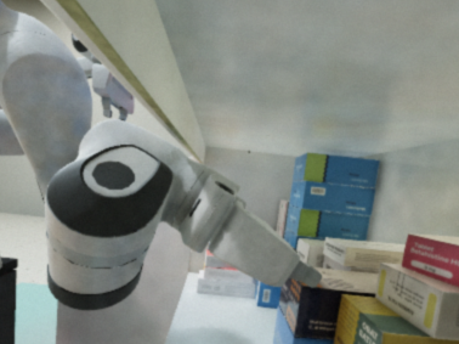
For the blue box @ (367,174), the width is 6.3 centimeters.
The estimated depth of the blue box @ (367,174) from the camera is 53.3 centimeters.
